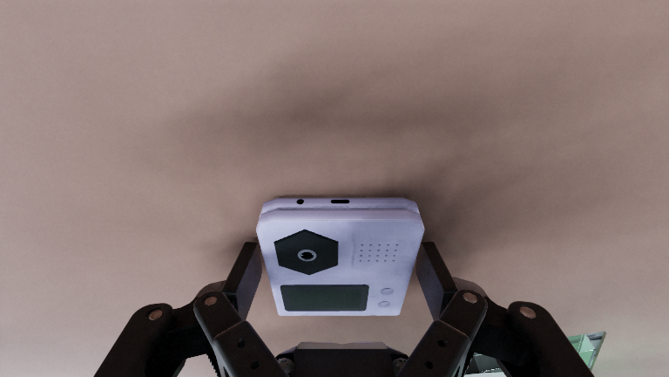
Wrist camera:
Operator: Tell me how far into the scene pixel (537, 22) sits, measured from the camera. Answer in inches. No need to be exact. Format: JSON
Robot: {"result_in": 3}
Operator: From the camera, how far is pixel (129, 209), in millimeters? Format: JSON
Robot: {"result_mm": 139}
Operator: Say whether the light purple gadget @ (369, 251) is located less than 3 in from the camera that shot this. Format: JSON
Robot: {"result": false}
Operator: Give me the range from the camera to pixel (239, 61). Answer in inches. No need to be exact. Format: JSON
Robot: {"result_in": 4}
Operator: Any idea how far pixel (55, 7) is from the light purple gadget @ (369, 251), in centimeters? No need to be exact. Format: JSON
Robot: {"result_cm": 14}
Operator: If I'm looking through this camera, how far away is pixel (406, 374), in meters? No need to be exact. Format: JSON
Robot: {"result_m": 0.08}
